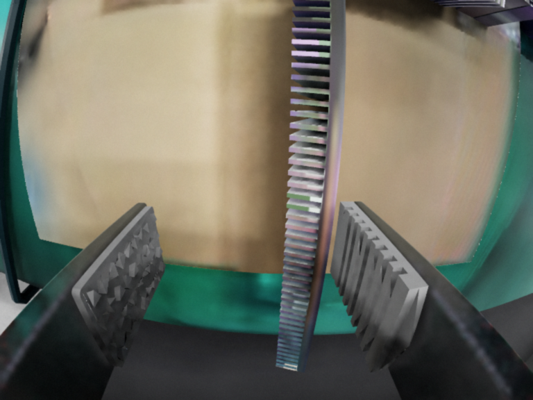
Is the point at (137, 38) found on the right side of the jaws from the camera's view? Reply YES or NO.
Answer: NO
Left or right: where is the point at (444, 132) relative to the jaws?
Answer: Right
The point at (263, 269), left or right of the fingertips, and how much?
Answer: Right by 0.005m
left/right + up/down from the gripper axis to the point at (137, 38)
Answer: Left by 0.051m, then up by 0.074m
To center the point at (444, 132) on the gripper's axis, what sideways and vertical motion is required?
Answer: Right by 0.102m, then up by 0.031m
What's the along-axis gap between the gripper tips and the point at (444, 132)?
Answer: Approx. 0.048m
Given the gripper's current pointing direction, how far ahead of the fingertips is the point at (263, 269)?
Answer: Approx. 0.048m
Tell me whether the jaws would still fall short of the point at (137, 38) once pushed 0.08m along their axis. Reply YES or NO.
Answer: NO
